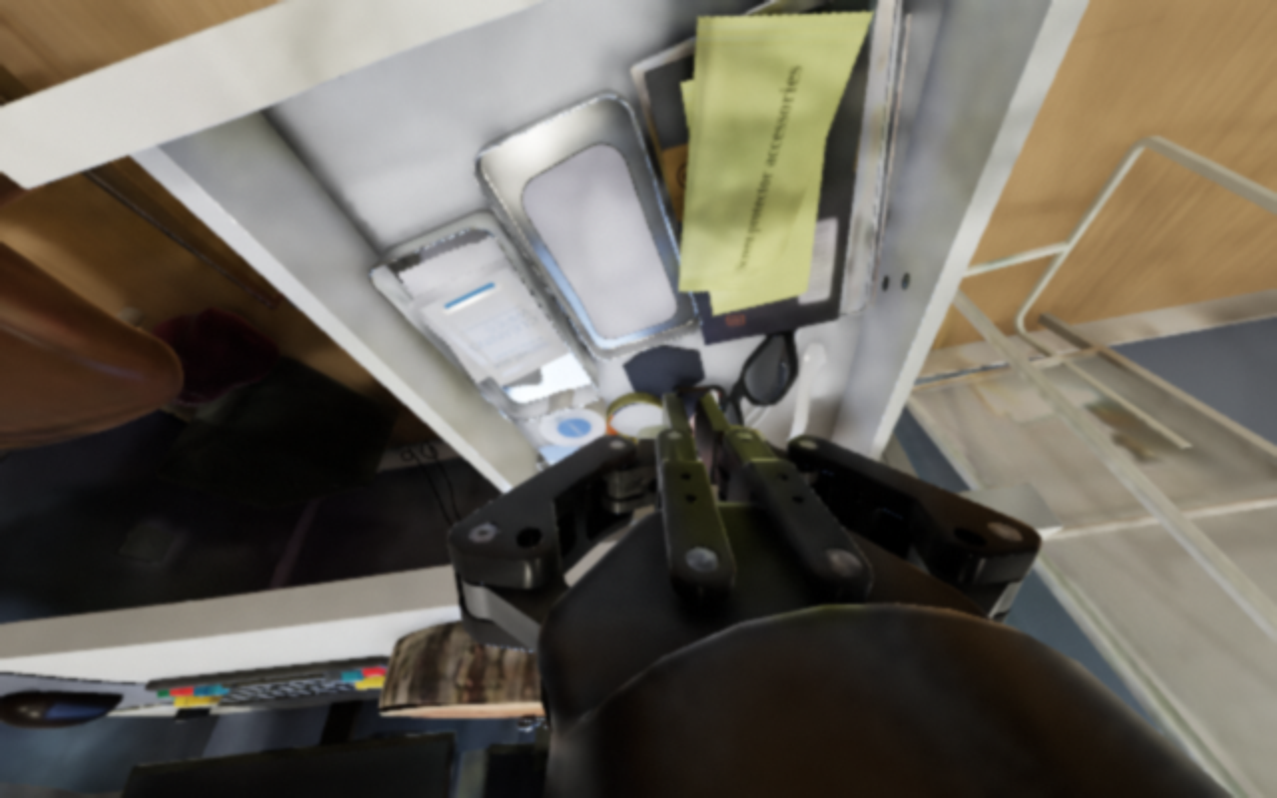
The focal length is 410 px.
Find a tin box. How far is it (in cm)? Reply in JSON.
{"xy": [384, 274], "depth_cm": 23.6}
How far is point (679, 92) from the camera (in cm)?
17.5
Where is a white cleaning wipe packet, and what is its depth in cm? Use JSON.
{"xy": [479, 260], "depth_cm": 22.9}
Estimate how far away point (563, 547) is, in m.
0.109
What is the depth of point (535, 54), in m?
0.172
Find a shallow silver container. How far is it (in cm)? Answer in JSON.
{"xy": [577, 200], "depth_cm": 21.6}
